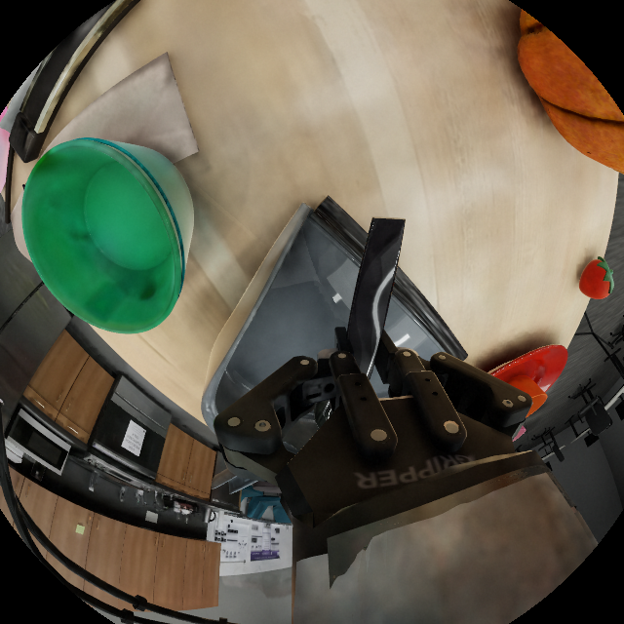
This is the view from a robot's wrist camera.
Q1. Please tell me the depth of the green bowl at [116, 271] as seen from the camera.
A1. 5.7 in

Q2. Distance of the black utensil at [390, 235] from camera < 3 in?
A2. Nope

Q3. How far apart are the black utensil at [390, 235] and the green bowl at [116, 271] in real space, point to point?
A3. 7.1 in

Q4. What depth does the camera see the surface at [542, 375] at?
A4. 11.0 in

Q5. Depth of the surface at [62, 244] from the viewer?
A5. 4.2 in

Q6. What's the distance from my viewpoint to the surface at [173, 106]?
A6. 3.7 in

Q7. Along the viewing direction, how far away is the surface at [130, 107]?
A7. 3.5 in

